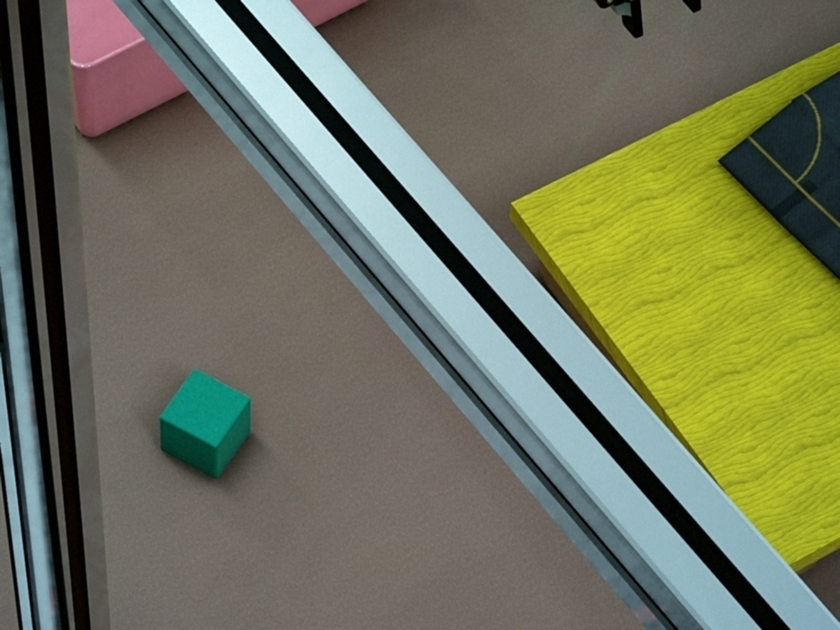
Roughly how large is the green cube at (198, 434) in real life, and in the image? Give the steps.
Actual span ≈ 6.8 cm
Edges: (184, 462), (225, 385)
Span in pixels = sqrt((225 - 184)^2 + (462 - 385)^2) = 87 px
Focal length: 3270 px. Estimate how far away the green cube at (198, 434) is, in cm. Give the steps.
Depth = focal length * actual span / span in pixels = 3270 * 6.8 / 87 = 255.6 cm
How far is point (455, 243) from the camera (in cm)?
115.4
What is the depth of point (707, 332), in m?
2.42
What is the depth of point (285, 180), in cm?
119.4
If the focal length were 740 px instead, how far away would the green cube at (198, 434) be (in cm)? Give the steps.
Depth = focal length * actual span / span in pixels = 740 * 6.8 / 87 = 57.8 cm
